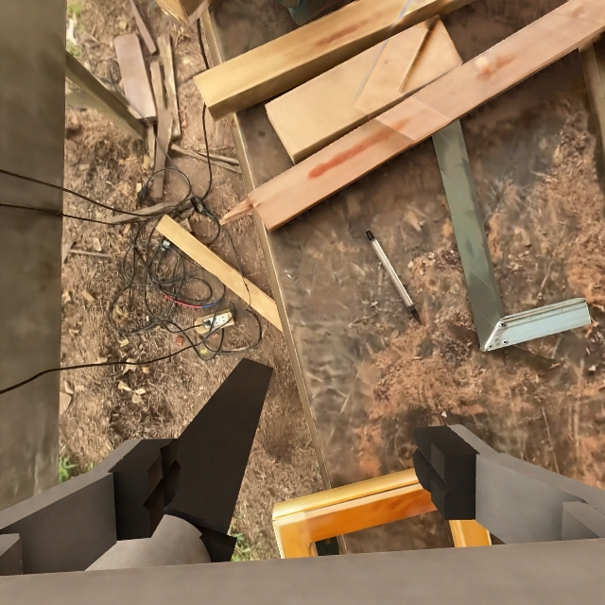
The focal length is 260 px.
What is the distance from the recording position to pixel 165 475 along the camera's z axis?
0.245 feet

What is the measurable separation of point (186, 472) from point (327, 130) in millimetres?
541

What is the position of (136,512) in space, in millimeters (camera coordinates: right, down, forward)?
(-41, 53, 64)

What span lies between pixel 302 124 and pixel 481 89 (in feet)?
0.711

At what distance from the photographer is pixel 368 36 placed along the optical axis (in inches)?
11.91

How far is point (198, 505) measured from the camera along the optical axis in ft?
1.203

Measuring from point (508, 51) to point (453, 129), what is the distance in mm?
89

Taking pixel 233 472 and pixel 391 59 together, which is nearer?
pixel 391 59

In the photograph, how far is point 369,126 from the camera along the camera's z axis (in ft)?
1.012

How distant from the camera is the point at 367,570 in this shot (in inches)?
1.25

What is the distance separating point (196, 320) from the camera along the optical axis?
1116 millimetres

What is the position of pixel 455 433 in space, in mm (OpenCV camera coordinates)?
(46, 39, 76)

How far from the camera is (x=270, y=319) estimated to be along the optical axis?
1119 millimetres

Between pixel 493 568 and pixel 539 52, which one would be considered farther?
pixel 539 52

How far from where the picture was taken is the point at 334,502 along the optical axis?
12.90 inches

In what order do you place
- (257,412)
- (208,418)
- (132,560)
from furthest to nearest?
(257,412), (208,418), (132,560)
